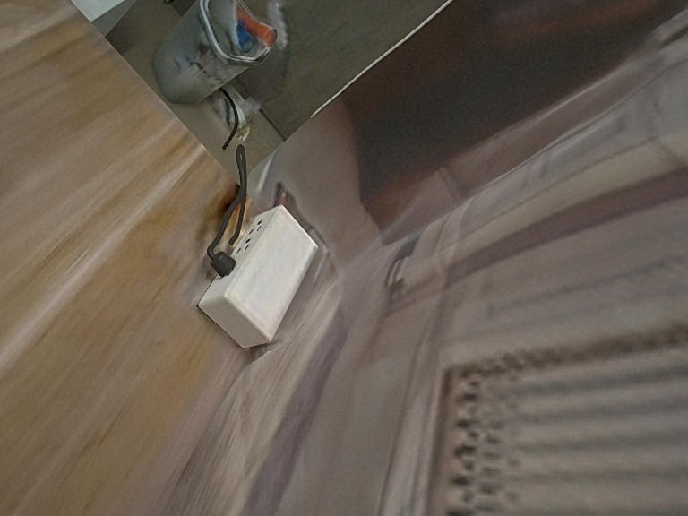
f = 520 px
1. Find the distance between the white power outlet box near (x=252, y=283) and the camera.
A) 18 cm
B) 85 cm
C) 51 cm
D) 30 cm
C) 51 cm
2. How far does the spot at pixel (x=673, y=146) lie from the point of view of this shot?
A) 28 cm
B) 45 cm
A) 28 cm
3. I'd like the distance from the camera to the tub near (x=176, y=63).
A) 330 cm
B) 158 cm
C) 228 cm
D) 109 cm
B) 158 cm
4. How big is the depth gap between the spot at pixel (x=431, y=143) and the spot at pixel (x=643, y=409)?
A) 85 cm
B) 58 cm
C) 40 cm
C) 40 cm
5. What's the distance to the spot at pixel (x=560, y=358) from the camera position?
A) 6 cm
B) 23 cm
C) 12 cm
D) 3 cm
B) 23 cm
6. How far does the camera sit from the spot at pixel (x=623, y=485)?
A) 19 cm
B) 38 cm
A) 19 cm
